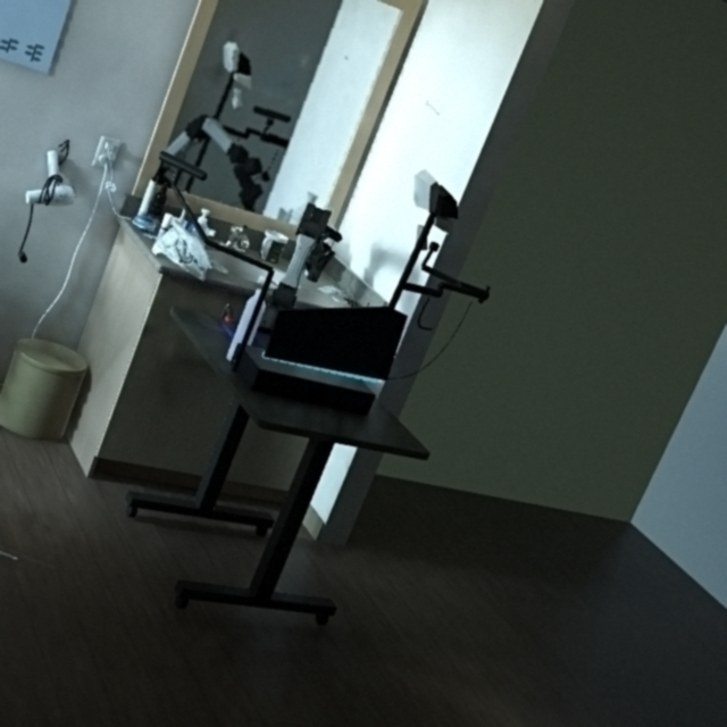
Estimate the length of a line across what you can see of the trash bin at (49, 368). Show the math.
Real size ≈ 38.5 cm
Opposite edges: (25, 436), (56, 343)
Size in pixels = sqrt((56 - 25)^2 + (436 - 343)^2) = 98 px
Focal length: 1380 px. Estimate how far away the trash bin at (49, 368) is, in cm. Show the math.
Distance from the camera = focal length * real size / size in pixels = 1380 * 38.5 / 98 = 542.1 cm
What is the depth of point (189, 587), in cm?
431.8
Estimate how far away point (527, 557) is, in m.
5.95
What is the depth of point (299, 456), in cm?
530.0
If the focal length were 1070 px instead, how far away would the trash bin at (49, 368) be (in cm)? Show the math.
Distance from the camera = focal length * real size / size in pixels = 1070 * 38.5 / 98 = 420.4 cm
